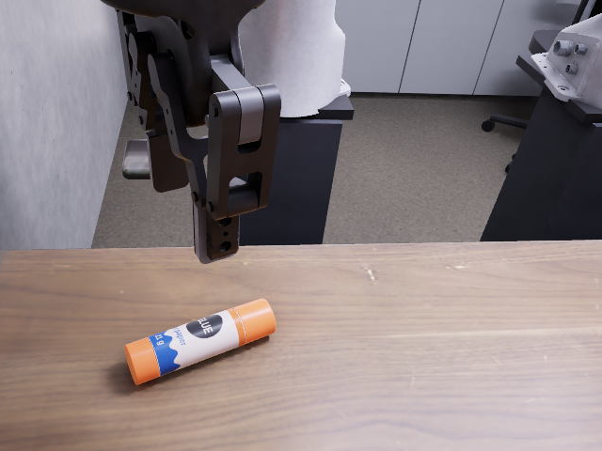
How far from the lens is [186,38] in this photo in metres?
0.21

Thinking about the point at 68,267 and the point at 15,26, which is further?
the point at 15,26

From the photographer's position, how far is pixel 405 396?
37.9 cm

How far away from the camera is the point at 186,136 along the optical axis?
0.23 m

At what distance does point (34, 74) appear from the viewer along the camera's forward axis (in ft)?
3.93

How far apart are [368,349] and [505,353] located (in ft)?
0.35

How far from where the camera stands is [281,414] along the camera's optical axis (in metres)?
0.36

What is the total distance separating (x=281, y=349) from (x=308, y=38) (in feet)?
1.25

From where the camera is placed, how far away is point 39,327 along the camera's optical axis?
391 millimetres

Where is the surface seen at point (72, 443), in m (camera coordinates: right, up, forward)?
(-0.140, -0.134, 0.327)

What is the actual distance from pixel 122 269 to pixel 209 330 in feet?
0.39

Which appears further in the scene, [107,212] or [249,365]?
[107,212]

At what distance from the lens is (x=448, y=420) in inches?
14.50

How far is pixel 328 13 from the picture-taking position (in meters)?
0.62

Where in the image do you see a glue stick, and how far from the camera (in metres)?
(215, 336), 0.372 metres

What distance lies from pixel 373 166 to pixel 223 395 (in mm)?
1947

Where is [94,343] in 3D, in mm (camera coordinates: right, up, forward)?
(-149, -85, 385)

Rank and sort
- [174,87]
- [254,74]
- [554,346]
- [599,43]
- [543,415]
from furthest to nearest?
[599,43] > [254,74] > [554,346] > [543,415] > [174,87]
